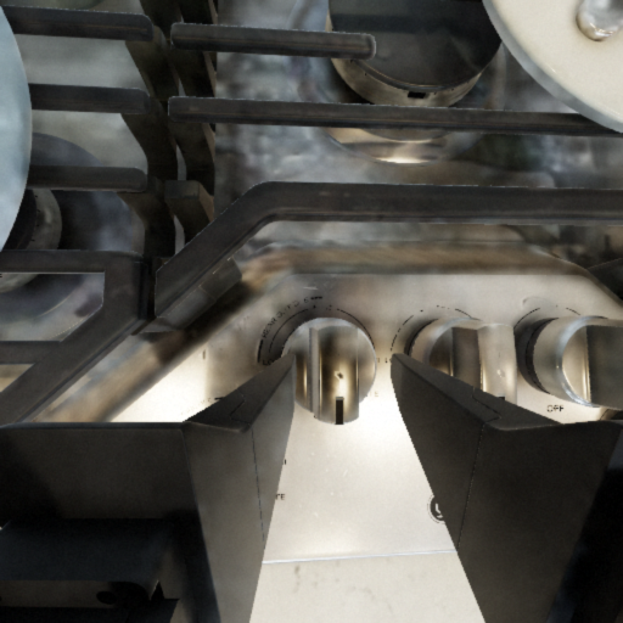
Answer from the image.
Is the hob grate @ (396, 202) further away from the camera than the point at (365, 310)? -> no
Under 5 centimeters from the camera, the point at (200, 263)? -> no
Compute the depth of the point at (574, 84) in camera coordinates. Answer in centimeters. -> ~11.7 centimeters
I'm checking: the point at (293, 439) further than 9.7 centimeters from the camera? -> yes
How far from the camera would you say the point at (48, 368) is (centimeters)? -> ~10.3 centimeters
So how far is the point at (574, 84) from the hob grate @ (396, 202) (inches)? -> ~3.5 inches
